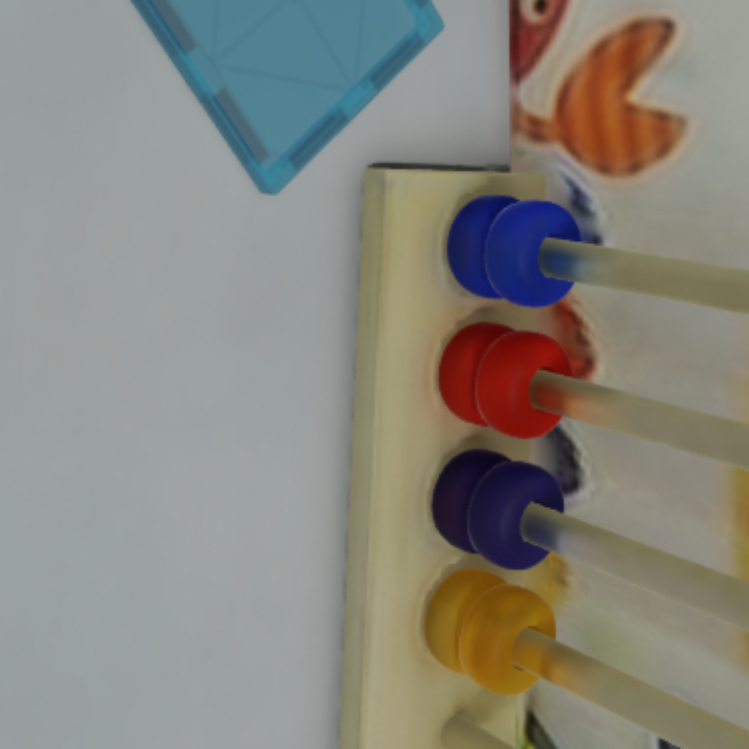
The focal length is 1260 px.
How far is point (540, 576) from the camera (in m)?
0.409
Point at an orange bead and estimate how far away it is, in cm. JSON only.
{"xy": [480, 647], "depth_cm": 34.4}
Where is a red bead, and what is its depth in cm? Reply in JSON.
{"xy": [504, 371], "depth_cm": 33.8}
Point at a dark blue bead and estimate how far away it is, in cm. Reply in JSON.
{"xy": [506, 502], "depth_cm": 34.1}
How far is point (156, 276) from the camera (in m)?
0.309
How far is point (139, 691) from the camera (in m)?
0.316
